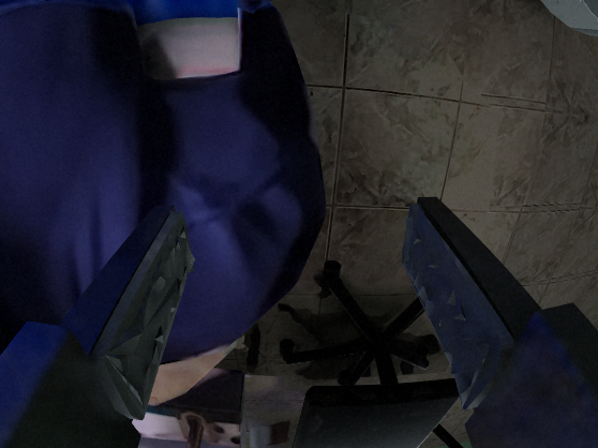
need to line the fingers up with point (247, 10), which way, left or right?
Answer: For point (247, 10), it's left.
Right or left: which way to slide the gripper toward point (168, 182)?
Answer: Pretty sure it's left.
Robot self-check: advance 2 cm in gripper direction; still short of point (247, 10)? (yes/no)
Answer: Yes.
